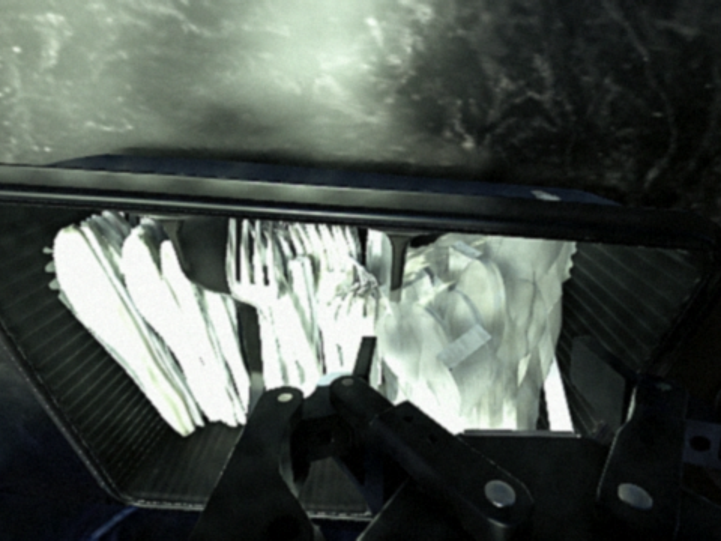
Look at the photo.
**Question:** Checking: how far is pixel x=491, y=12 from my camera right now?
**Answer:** 5.6in.

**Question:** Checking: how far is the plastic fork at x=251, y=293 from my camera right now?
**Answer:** 7.0in.

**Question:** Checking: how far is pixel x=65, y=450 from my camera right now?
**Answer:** 14.5in.

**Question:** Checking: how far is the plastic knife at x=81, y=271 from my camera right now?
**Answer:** 7.1in.

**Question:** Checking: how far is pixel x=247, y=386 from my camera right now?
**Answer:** 9.7in.

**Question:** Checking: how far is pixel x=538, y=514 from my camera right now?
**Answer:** 2.6in.

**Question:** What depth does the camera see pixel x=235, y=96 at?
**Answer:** 6.9in.

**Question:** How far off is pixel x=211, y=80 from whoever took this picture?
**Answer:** 6.8in.

